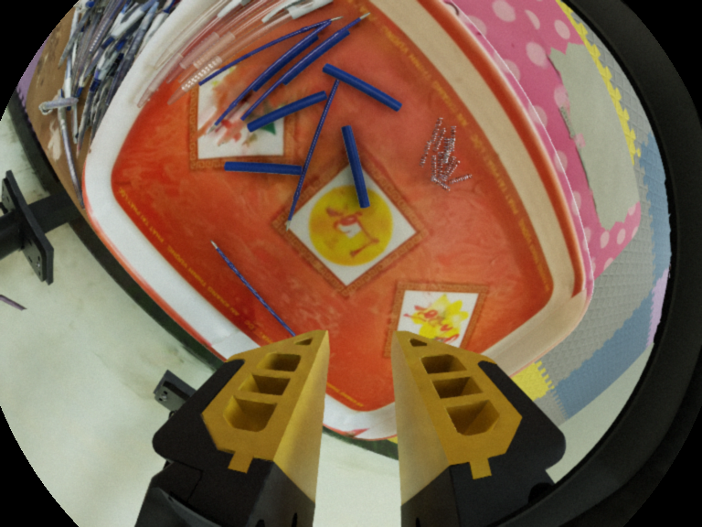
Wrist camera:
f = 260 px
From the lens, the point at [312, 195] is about 6.7 inches away.
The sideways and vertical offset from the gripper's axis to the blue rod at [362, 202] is 0.1 inches right and 0.9 inches up.
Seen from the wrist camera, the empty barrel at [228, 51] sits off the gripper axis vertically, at 5.3 inches up.
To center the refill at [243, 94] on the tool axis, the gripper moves 2.9 inches left and 3.9 inches up.
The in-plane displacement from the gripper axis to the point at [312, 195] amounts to 1.3 inches left and 1.1 inches up.
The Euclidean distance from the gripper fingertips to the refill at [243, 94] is 6.2 inches.
